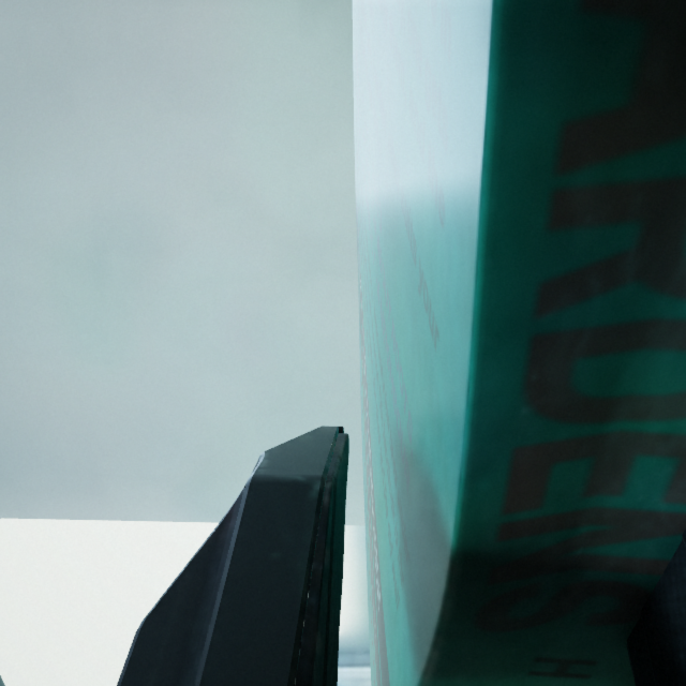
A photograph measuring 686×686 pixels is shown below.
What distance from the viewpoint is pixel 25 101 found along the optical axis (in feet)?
3.774

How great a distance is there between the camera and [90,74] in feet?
3.668

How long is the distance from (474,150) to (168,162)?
1239 millimetres

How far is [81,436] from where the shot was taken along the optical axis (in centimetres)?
167.6

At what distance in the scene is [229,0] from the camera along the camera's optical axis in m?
1.039

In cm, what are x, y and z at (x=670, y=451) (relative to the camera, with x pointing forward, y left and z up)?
(6.2, -2.6, -0.9)

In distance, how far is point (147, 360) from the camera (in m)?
1.533

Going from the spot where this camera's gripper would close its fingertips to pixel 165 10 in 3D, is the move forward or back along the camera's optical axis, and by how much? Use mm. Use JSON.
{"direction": "forward", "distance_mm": 949}

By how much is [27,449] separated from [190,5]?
3.545 feet

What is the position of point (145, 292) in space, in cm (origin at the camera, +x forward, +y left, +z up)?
(141.3, 36.6, 9.4)

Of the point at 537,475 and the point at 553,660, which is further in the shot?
the point at 553,660

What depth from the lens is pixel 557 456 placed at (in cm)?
6.1

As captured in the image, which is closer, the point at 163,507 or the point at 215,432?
the point at 215,432

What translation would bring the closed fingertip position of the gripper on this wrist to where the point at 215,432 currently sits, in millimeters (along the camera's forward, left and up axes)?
(1558, 294, -184)

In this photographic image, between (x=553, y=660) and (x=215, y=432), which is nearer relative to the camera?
(x=553, y=660)

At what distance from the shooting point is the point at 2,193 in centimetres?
126.7

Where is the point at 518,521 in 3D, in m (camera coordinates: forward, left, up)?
(0.067, -0.015, -0.016)

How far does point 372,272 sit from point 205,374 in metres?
1.455

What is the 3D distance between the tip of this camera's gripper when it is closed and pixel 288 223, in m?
1.219

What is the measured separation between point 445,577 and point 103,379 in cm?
158.3

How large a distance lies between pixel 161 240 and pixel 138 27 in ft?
1.220

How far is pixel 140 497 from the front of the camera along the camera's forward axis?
179.3cm

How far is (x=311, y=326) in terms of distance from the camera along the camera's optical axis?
1.462 m

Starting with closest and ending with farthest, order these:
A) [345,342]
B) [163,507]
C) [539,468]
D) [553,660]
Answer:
[539,468], [553,660], [345,342], [163,507]

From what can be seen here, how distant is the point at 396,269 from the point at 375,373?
4.0 cm

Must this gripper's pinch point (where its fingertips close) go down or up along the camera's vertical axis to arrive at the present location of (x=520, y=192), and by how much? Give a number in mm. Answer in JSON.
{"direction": "up", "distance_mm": 19}

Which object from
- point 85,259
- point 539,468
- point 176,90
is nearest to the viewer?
point 539,468
